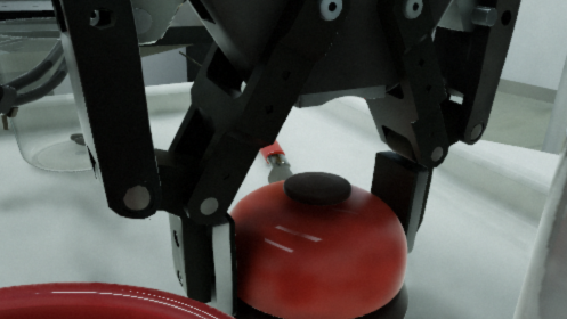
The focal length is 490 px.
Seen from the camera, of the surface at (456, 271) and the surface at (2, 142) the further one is the surface at (2, 142).
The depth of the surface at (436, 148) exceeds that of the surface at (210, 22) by 42 mm.
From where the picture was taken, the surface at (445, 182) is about 309 mm away.
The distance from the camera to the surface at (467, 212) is 275 mm.
